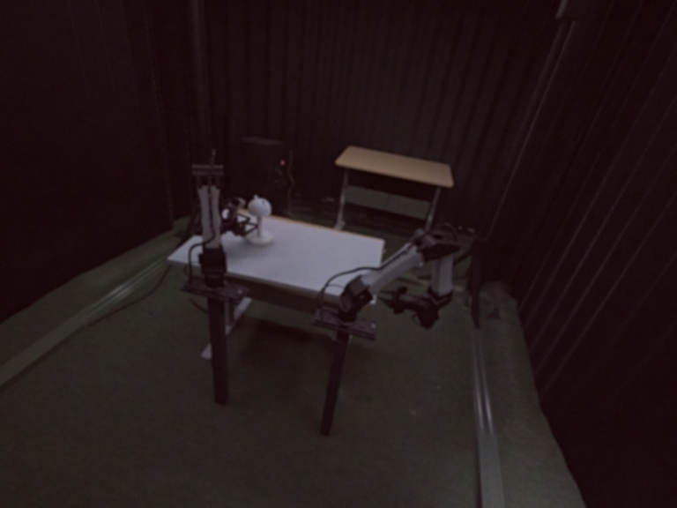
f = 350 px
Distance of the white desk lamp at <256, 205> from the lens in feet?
roughly 4.6 feet

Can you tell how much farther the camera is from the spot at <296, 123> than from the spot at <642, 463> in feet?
roughly 6.6 feet

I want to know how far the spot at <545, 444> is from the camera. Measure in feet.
roughly 5.0 feet

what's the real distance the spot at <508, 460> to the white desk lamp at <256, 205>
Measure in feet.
roughly 4.8 feet

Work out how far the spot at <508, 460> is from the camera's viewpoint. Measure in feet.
roughly 4.7 feet

